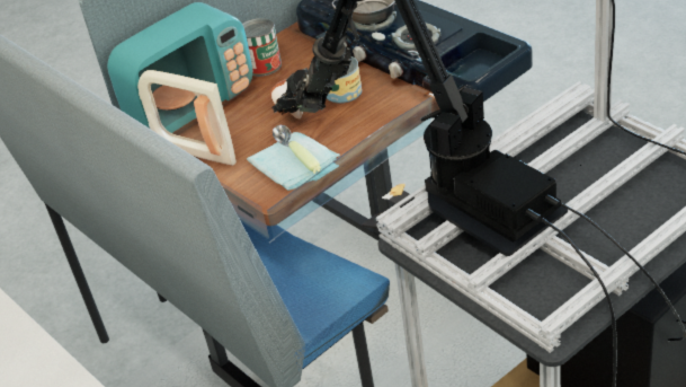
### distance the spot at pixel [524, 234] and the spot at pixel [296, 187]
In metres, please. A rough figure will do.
0.4

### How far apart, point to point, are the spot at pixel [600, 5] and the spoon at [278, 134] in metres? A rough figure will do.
0.6

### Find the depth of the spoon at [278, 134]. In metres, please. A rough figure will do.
1.8

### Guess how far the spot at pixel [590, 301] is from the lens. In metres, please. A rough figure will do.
1.4

